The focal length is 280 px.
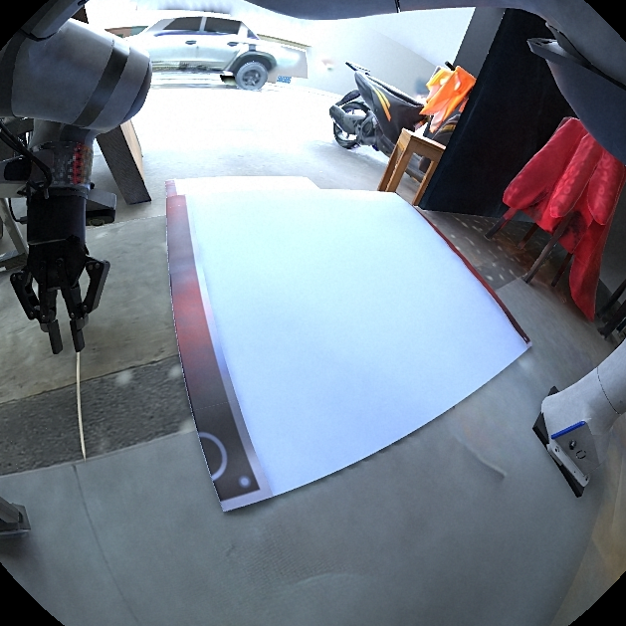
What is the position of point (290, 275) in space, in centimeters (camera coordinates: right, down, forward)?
(-3.9, -6.5, 47.7)

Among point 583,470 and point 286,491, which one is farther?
point 583,470

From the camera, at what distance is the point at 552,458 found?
337mm

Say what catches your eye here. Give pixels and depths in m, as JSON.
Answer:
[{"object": "red cloth", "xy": [574, 186], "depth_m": 0.528}]

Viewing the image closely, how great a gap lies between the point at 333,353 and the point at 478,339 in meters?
0.323

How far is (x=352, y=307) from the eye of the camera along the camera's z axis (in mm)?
463

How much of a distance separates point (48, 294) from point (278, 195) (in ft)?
1.919

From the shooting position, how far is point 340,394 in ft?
1.139

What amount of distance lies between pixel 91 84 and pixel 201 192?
3.542 feet

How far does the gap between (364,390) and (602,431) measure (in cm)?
46.5

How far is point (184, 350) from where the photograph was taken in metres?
0.325

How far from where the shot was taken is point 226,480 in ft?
0.784

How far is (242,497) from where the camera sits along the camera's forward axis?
231 millimetres

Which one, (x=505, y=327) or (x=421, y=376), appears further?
(x=505, y=327)

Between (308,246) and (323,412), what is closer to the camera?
(323,412)

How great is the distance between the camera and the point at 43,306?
0.681 feet

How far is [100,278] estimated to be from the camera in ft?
0.772

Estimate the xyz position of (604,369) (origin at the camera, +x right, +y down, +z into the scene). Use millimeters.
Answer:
(504, 103, 289)
